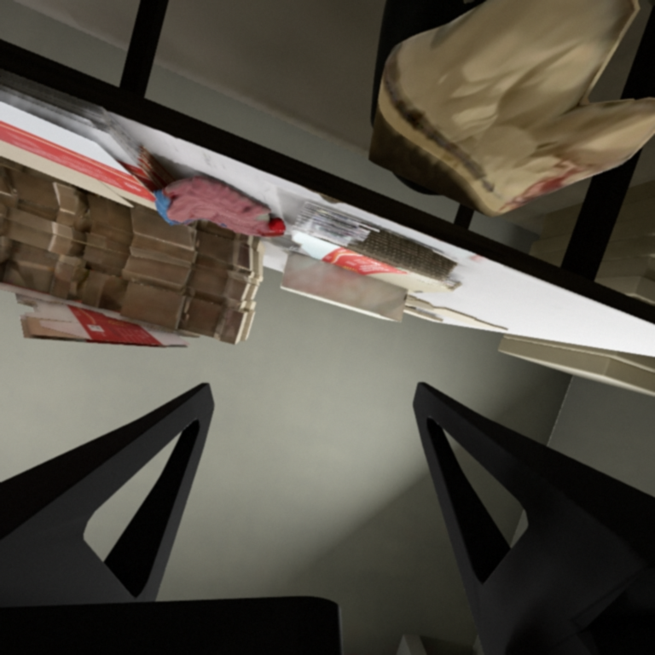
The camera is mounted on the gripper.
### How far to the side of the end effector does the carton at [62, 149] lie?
left by 27.3 cm

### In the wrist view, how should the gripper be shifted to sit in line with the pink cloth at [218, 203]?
left by 12.6 cm, then up by 5.8 cm

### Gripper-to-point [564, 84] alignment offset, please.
right by 22.1 cm, then up by 15.8 cm

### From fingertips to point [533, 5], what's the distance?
~34.2 cm

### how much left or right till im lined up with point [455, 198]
right by 18.2 cm

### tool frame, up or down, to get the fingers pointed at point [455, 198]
up

